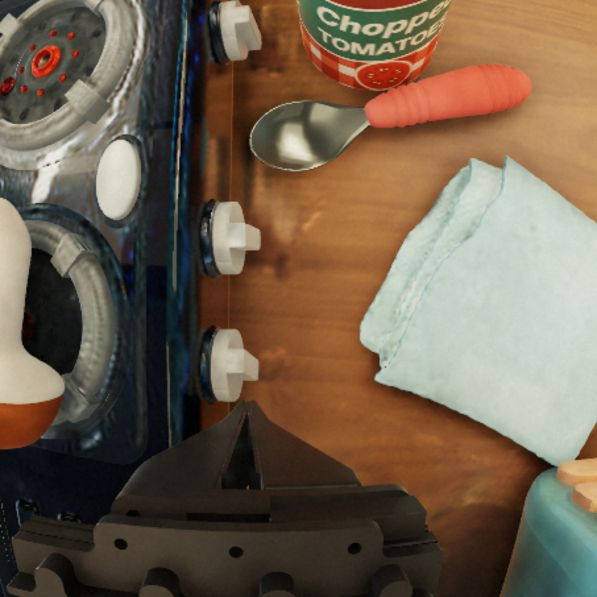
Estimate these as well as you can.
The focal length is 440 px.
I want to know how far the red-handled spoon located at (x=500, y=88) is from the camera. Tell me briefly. Somewhere near 0.165 m.
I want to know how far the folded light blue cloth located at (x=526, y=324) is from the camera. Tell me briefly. Somewhere near 0.170 m.
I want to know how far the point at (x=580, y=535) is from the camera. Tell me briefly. Somewhere near 0.110 m.
